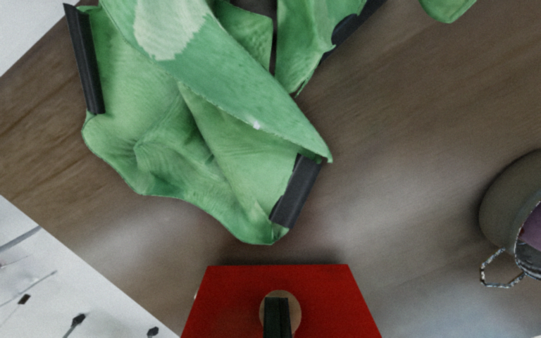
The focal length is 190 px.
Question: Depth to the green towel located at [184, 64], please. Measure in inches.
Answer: The camera is 2.6 inches from the green towel located at [184, 64].

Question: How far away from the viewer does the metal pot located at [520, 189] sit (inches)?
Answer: 4.6 inches or so.

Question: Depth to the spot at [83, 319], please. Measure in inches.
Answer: The depth is 49.7 inches.

